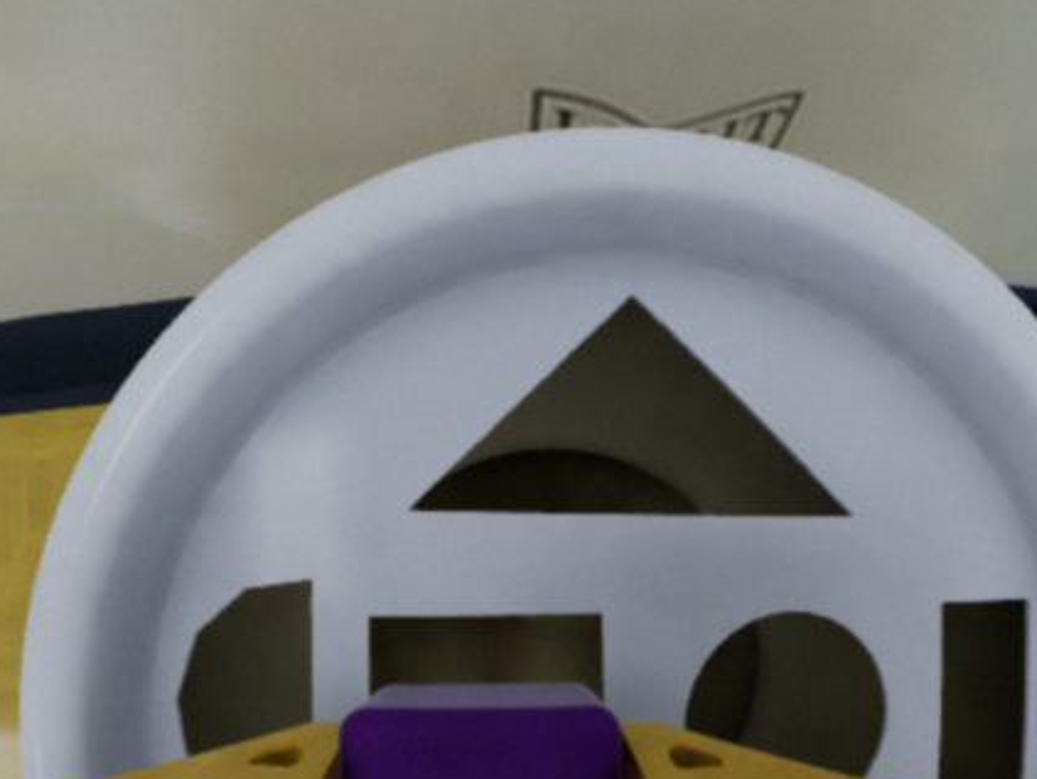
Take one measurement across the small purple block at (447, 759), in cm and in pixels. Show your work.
Real size ≈ 2.9 cm
Edge pixels: (339, 759), (621, 759)
Size in pixels = 621 - 339 = 282 px
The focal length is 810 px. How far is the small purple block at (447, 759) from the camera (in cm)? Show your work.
Distance = focal length * real size / size in pixels = 810 * 2.9 / 282 = 8.3 cm
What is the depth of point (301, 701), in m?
0.24
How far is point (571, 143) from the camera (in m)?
0.11
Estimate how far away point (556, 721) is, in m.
0.08
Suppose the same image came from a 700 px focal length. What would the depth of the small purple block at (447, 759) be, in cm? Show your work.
Distance = focal length * real size / size in pixels = 700 * 2.9 / 282 = 7.2 cm
